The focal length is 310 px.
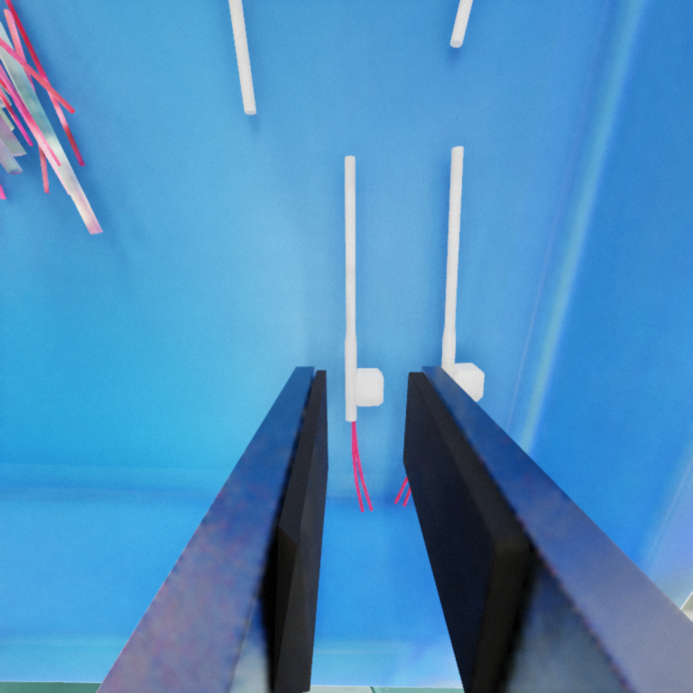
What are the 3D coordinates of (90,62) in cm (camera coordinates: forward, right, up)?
(6.3, -5.1, 5.7)

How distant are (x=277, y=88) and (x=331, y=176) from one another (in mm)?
19

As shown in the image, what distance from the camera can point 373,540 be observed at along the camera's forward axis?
0.280 ft

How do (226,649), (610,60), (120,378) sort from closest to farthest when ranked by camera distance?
(226,649), (610,60), (120,378)

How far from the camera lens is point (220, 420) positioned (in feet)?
0.287

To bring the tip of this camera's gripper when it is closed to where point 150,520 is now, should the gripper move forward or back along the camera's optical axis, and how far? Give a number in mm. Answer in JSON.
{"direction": "forward", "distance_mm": 18}

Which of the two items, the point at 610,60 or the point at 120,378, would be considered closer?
the point at 610,60

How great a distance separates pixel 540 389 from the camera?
80 millimetres

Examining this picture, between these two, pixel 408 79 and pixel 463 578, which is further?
pixel 408 79

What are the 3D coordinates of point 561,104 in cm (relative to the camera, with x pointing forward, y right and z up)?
(6.6, 4.5, 5.1)

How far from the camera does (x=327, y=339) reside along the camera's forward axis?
0.264ft

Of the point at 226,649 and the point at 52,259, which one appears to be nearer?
the point at 226,649

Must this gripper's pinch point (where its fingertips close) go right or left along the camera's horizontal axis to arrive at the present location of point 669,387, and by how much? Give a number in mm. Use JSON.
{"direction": "right", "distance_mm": 51}

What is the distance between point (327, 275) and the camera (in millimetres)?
76

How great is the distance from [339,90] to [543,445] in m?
0.094

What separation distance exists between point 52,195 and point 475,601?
0.106m

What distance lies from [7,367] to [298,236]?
0.276 ft

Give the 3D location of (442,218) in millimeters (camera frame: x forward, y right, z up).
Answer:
(72, 22, 29)

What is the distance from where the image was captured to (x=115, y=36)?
6.2 centimetres

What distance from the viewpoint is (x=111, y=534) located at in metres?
0.084

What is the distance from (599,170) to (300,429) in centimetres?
7.8

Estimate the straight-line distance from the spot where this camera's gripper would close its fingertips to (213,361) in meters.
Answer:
0.043

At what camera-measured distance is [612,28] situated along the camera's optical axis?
2.39 inches

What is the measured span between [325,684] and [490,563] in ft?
0.229

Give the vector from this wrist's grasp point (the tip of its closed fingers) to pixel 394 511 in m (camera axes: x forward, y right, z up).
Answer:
(0.024, 0.010, -0.033)

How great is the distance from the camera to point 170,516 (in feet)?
0.292

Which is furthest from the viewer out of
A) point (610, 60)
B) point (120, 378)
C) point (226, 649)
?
point (120, 378)
